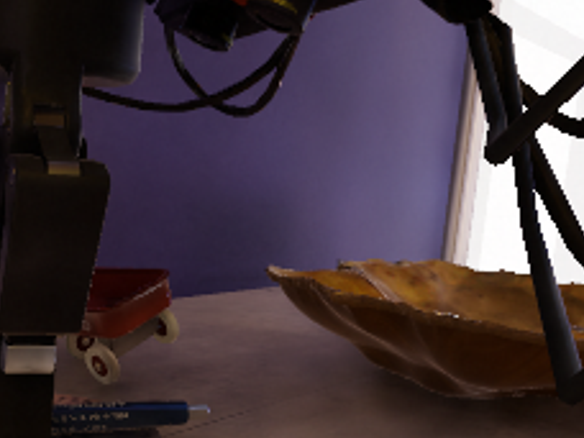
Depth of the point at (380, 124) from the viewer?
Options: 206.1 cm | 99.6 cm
99.6 cm
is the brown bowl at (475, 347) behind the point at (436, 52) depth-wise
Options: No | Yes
No
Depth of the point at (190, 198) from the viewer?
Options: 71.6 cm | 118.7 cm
71.6 cm
